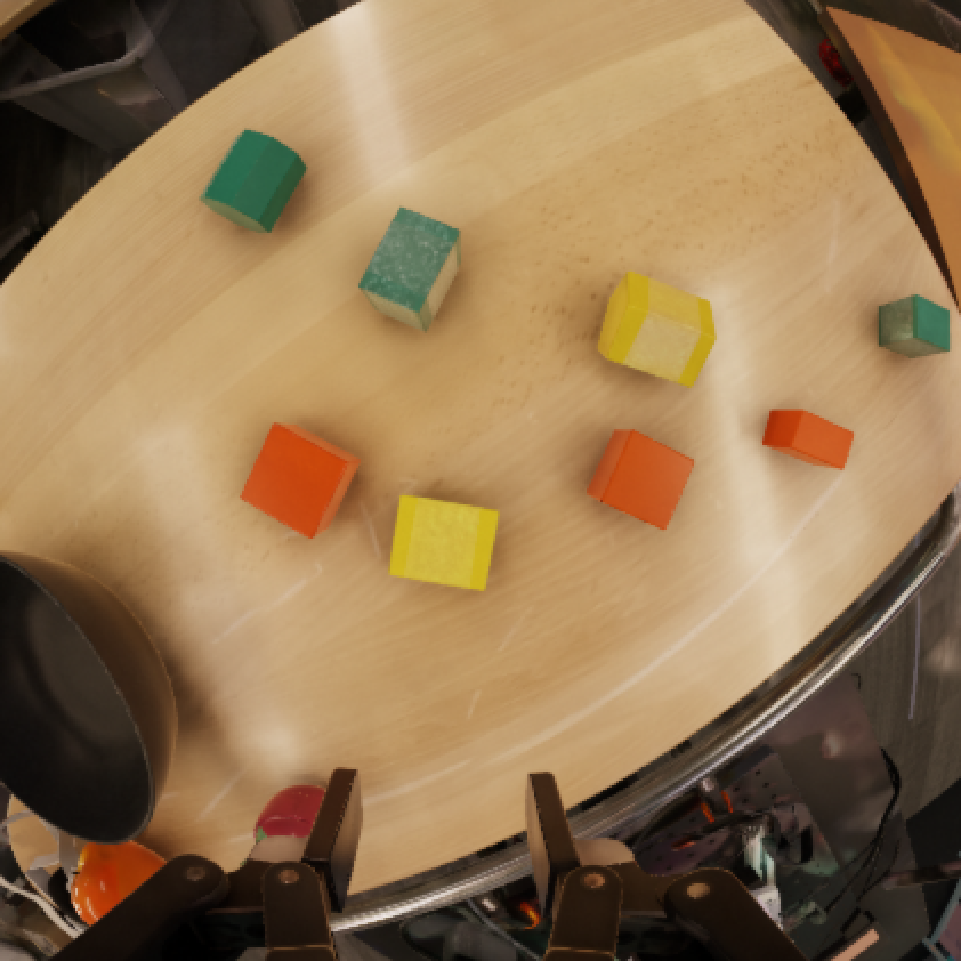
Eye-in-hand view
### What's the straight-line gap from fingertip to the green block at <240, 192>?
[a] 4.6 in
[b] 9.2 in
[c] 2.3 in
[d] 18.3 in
[b]

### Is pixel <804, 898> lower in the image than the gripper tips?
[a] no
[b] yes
[b]

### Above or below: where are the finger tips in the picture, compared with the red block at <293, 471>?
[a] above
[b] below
[b]

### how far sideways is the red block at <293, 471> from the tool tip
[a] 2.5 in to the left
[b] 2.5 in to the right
[a]

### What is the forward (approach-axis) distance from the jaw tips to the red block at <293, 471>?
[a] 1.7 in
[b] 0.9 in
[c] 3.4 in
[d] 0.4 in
[c]

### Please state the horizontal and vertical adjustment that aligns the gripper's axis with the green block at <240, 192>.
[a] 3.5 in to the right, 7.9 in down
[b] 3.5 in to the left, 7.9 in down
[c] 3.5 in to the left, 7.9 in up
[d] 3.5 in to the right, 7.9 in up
[c]

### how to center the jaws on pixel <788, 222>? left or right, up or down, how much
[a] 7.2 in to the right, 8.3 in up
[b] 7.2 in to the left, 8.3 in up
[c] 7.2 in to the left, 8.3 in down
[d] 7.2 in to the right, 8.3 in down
[a]

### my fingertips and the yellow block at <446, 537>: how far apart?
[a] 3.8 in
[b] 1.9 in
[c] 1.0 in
[a]

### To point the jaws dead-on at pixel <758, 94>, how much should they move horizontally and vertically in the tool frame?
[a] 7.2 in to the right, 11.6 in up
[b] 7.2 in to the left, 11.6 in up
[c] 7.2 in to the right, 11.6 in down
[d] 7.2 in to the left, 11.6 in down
[a]

